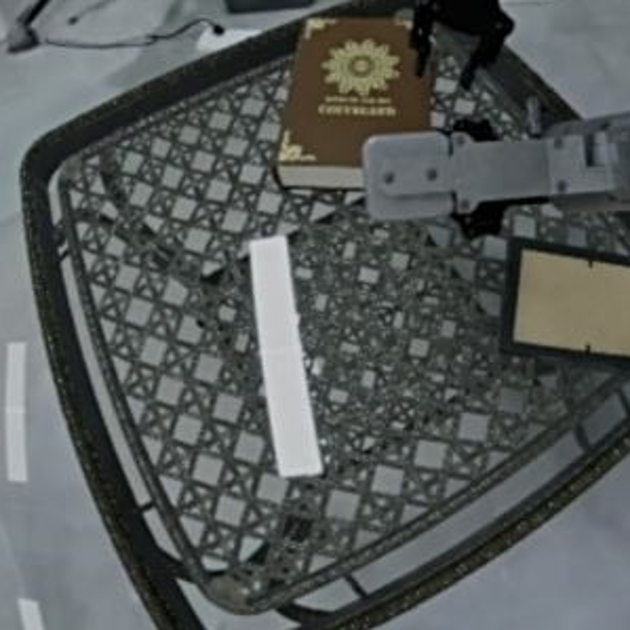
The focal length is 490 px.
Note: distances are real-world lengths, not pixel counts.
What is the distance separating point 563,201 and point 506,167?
0.219 ft

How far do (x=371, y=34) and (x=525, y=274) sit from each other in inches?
12.46

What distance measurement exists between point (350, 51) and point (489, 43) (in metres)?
0.174

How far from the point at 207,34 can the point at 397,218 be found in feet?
4.987

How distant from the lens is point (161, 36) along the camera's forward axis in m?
1.475

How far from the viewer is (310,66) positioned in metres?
0.477

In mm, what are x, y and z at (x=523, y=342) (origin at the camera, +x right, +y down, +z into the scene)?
(175, 29, 397)

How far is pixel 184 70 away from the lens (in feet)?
1.836

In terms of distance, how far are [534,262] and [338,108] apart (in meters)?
0.244

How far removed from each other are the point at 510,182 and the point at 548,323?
0.768 feet

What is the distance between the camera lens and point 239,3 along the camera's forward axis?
1418 mm

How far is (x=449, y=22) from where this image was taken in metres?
0.346

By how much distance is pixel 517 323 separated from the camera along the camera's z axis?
16.07 inches

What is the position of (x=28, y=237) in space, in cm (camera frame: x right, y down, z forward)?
(-33.3, -6.6, 50.4)

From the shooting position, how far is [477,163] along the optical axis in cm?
21.2

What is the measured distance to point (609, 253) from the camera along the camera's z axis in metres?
0.407

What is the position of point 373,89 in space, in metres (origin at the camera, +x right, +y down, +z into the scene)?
(0.057, -0.227, 0.457)

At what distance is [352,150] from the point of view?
0.437m
